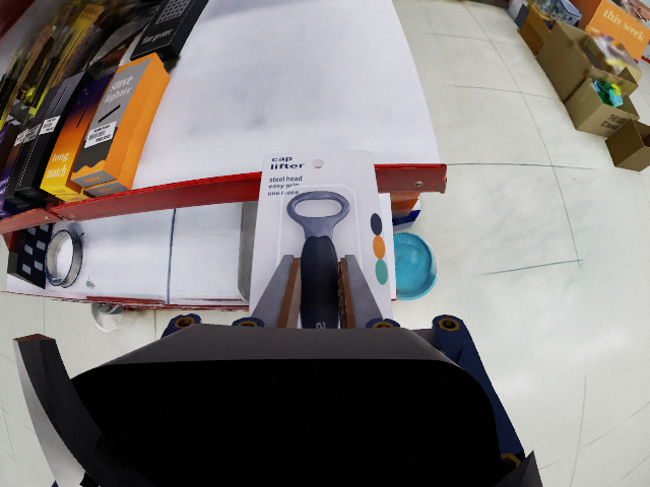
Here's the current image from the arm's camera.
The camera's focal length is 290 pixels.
The black box at [43, 154] lies roughly 41 cm from the fingertips.
Straight-line range from the fingertips to the long match box at [80, 124]: 37 cm.
In the gripper's forward direction, the gap from the tips to the stove lighter box at [132, 92] measures 18 cm.
The lateral correction needed for the stove lighter box at [132, 92] is to the left.
To line up on the stove lighter box at [132, 92], the camera view shows the gripper should go up.
